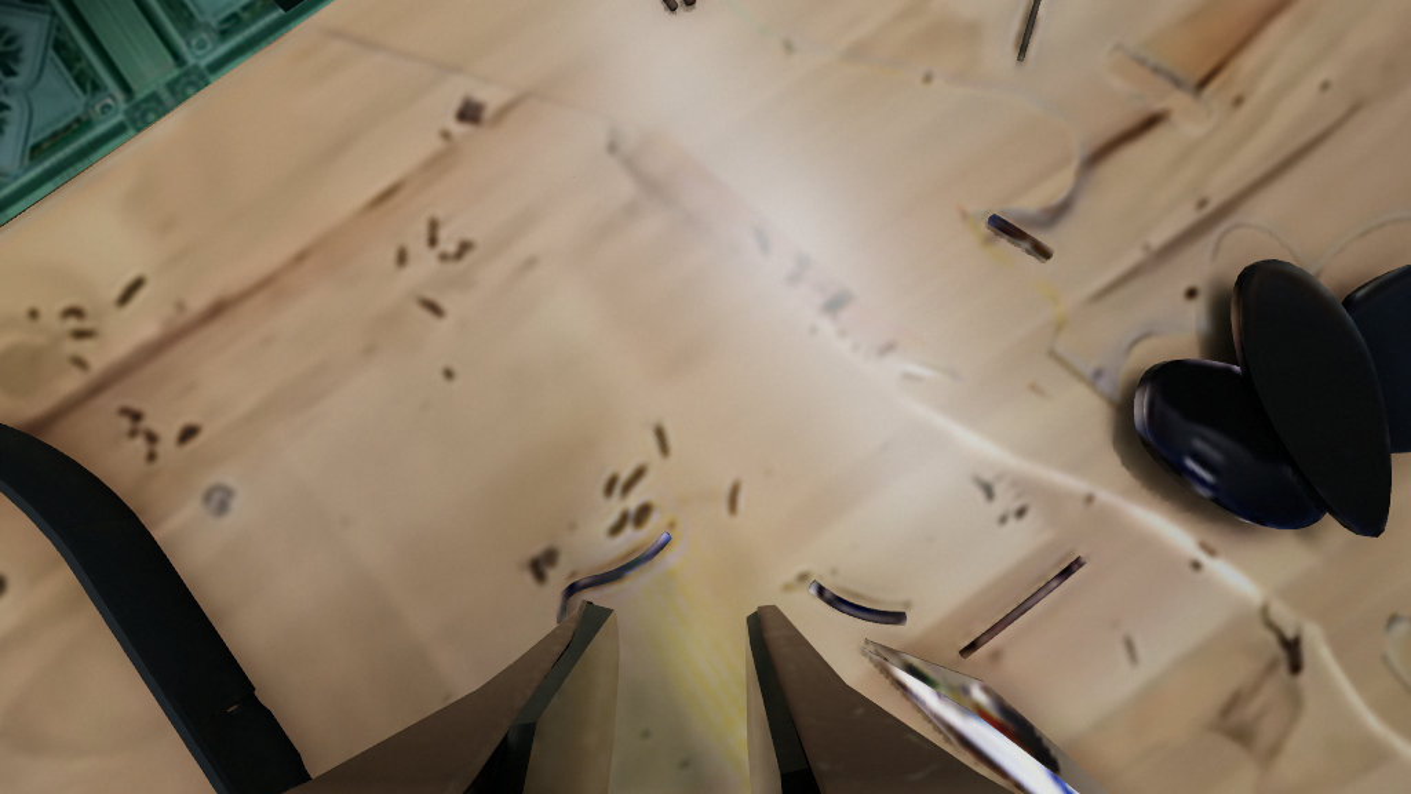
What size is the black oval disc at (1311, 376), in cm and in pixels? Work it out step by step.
True size ≈ 6.1 cm
Opposite edges: (1254, 262), (1386, 526)
Size in pixels = sqrt((1386 - 1254)^2 + (526 - 262)^2) = 295 px
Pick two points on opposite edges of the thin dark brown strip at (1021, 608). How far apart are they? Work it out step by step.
True size ≈ 3.5 cm
Opposite edges: (961, 656), (1084, 559)
Size in pixels = sqrt((1084 - 961)^2 + (656 - 559)^2) = 157 px
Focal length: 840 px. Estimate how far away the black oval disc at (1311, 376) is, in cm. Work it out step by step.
Depth = focal length * true size / size in pixels = 840 * 6.1 / 295 = 17.4 cm
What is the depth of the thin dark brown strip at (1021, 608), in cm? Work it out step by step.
Depth = focal length * true size / size in pixels = 840 * 3.5 / 157 = 18.7 cm
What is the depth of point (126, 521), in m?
0.185
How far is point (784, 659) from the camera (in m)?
0.093
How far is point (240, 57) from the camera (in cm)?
73.4
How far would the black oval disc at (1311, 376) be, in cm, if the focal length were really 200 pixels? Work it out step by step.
Depth = focal length * true size / size in pixels = 200 * 6.1 / 295 = 4.1 cm
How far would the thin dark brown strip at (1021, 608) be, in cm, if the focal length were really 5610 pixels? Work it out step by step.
Depth = focal length * true size / size in pixels = 5610 * 3.5 / 157 = 125.1 cm
